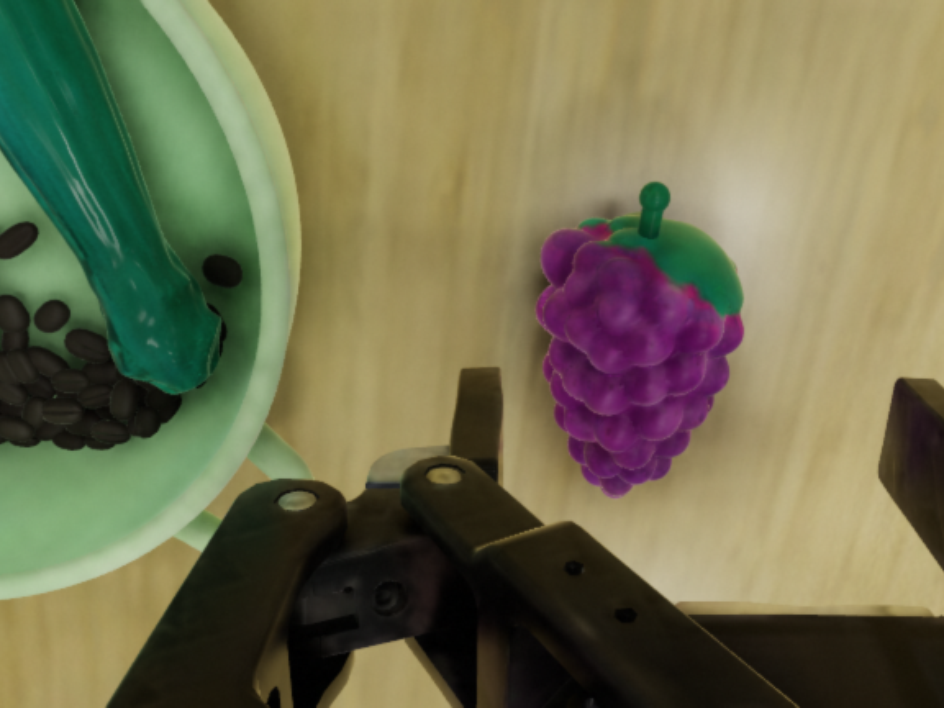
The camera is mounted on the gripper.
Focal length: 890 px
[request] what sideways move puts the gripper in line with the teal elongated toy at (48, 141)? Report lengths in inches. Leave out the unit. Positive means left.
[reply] +5.0
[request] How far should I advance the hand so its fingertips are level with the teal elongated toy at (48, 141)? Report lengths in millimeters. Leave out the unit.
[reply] 30
